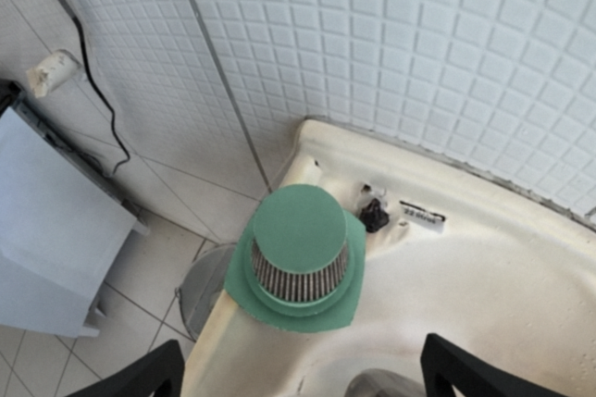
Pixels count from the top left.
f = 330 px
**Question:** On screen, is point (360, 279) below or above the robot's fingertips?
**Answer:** Point (360, 279) appears above the robot's fingertips in the photo.

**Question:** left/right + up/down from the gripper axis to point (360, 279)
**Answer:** The sideways and vertical offset from the gripper's axis to point (360, 279) is 4.6 cm to the right and 5.1 cm down.

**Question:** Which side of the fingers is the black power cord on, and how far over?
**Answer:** 23.5 cm to the left to line up with the black power cord.

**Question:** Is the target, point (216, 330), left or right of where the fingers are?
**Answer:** I'd say left.

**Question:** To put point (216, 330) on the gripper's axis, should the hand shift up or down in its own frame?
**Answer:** To aim directly at point (216, 330), the end effector must shift, in its own frame, down.

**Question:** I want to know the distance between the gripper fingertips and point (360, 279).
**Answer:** About 14.8 cm from point (360, 279).

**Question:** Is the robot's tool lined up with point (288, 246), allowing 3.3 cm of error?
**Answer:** yes

